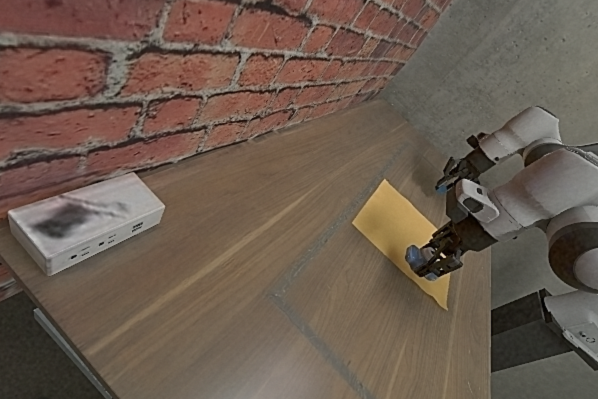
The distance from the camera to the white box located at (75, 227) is 0.336 m.
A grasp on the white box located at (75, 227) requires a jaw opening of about 0.082 m.
